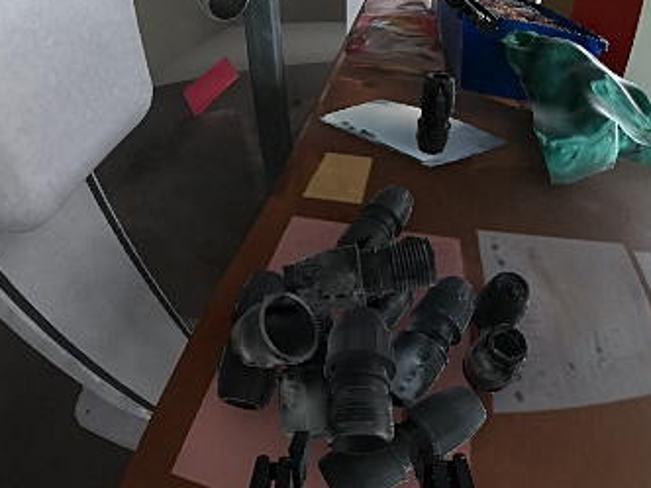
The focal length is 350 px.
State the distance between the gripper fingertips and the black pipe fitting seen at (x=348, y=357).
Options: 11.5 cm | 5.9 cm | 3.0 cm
5.9 cm
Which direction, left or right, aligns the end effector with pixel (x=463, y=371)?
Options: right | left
right
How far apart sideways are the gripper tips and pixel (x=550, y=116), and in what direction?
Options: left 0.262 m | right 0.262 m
right 0.262 m
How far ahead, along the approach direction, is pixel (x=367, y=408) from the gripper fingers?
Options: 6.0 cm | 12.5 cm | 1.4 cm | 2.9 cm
1.4 cm
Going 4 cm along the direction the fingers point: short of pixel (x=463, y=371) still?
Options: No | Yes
Yes
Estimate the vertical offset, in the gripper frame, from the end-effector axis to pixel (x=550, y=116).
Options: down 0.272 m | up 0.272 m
up 0.272 m
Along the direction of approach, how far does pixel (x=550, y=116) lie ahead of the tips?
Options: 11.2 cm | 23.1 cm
23.1 cm
